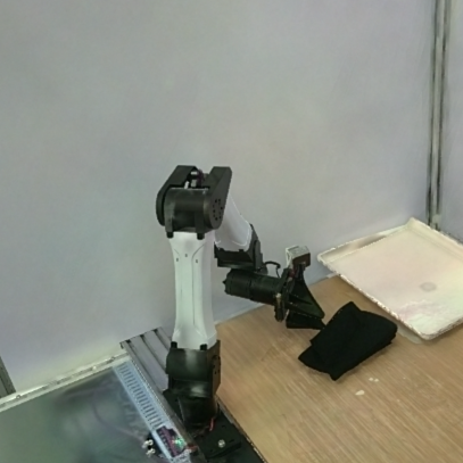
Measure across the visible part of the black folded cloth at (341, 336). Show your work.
Real size ≈ 10.3 cm
Edges: (327, 323), (366, 359)
Apparent size = √((366 − 327)² + (359 − 323)²) = 53 px
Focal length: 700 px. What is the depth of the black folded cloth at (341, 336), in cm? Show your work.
Depth = focal length × real size ÷ apparent size = 700 × 10.3 ÷ 53 = 136.0 cm
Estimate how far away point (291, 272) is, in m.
1.383
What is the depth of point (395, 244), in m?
1.700
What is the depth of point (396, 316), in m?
1.434
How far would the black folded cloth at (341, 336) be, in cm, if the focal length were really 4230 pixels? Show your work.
Depth = focal length × real size ÷ apparent size = 4230 × 10.3 ÷ 53 = 822.1 cm
